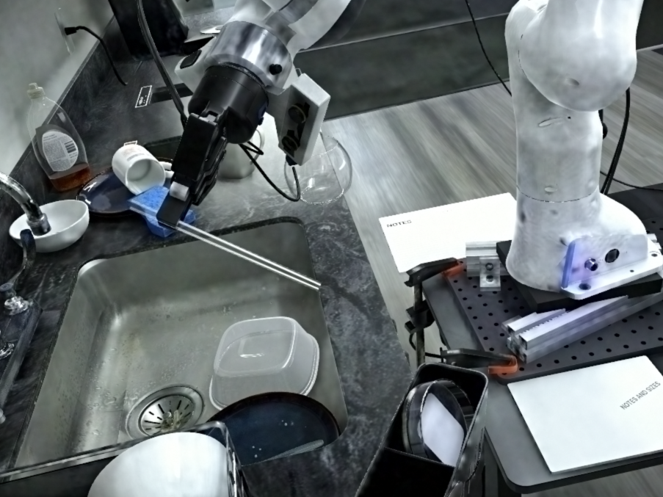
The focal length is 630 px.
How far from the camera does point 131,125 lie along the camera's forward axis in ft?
5.434

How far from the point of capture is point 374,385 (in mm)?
742

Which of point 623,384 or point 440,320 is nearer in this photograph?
point 623,384

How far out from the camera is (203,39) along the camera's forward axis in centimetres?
216.9

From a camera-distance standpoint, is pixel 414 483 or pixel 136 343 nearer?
pixel 414 483

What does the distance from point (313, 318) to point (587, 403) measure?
466mm

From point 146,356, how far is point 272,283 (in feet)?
0.853

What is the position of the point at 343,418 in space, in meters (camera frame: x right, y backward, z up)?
(0.017, -0.879, -0.239)

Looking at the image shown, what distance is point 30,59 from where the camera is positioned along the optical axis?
1.469 m

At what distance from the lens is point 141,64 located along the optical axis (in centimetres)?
216.5

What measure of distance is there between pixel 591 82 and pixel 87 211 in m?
0.865

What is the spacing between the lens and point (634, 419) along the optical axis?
0.784m

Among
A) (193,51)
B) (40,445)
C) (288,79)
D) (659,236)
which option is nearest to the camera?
(40,445)

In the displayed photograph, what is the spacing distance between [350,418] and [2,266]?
70.8cm

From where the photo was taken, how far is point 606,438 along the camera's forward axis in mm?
767

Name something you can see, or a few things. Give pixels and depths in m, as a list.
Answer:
- straw (309, 281): 0.624 m
- clear plastic container (299, 349): 0.962 m
- soap bottle (58, 158): 1.322 m
- sink strainer (158, 420): 0.984 m

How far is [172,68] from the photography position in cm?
207.5

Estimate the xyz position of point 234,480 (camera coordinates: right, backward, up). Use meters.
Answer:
(-0.077, -0.496, -0.184)
